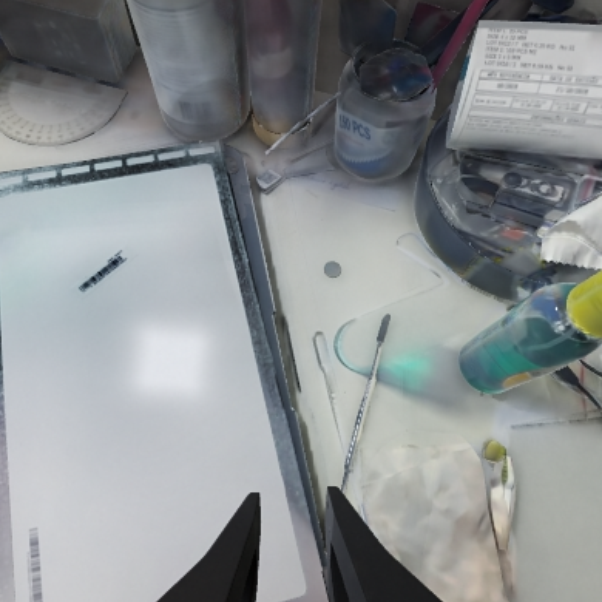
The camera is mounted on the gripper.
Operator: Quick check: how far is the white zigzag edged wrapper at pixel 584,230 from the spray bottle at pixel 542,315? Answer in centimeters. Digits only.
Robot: 9.0
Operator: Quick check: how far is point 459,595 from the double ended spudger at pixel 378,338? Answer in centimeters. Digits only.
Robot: 17.2
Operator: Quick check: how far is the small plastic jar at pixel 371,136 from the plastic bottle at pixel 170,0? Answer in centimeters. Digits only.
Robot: 15.3
